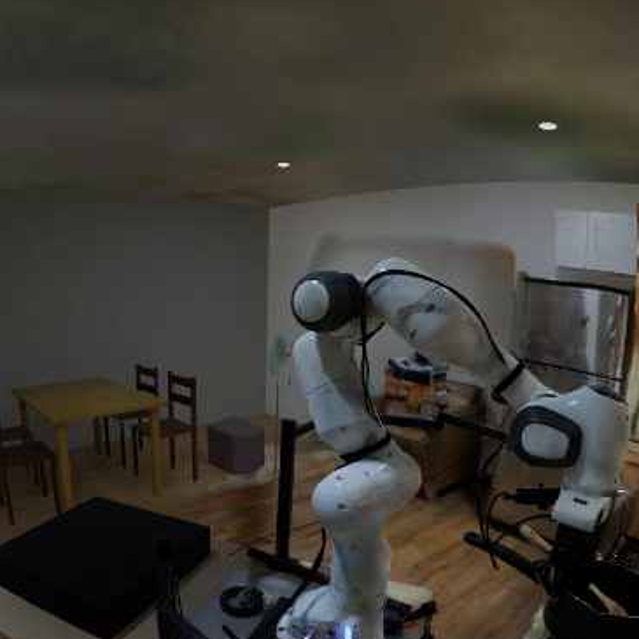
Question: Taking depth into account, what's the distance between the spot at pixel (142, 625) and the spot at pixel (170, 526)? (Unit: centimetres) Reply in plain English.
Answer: approx 33.4 cm

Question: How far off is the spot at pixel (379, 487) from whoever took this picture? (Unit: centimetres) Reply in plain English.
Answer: Roughly 74.8 cm from the viewpoint.

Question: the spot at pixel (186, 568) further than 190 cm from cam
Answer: No.

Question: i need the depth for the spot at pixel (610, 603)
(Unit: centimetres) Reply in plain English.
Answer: Roughly 64.0 cm.

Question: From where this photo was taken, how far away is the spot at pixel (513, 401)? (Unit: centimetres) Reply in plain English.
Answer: I'd estimate 76.3 cm.

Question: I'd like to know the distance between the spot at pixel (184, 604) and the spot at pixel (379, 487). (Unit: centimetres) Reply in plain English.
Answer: approx 58.3 cm

